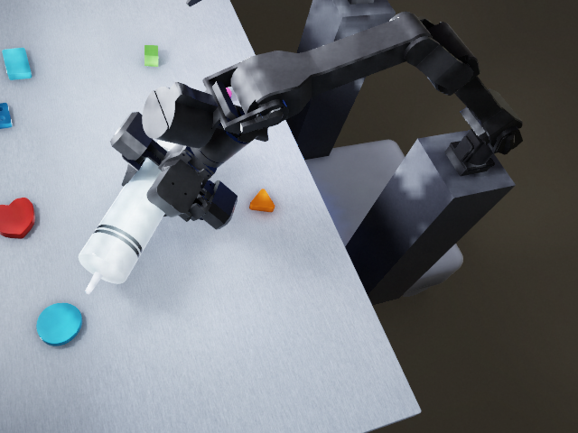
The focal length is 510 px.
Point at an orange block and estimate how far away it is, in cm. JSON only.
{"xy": [264, 206], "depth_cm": 81.8}
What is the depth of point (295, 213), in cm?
83.7
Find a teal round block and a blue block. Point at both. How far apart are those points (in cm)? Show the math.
Teal round block: at (49, 327), depth: about 66.6 cm
Blue block: at (2, 116), depth: about 83.7 cm
Gap across the image: about 33.9 cm
Depth gap = 83.7 - 66.6 = 17.1 cm
Total distance = sqrt(gap across the image^2 + depth gap^2) = sqrt(33.9^2 + 17.1^2) = 38.0 cm
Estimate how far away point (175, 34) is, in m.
1.024
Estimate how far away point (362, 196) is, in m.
1.561
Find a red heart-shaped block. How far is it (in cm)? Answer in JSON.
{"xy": [20, 224], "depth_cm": 73.5}
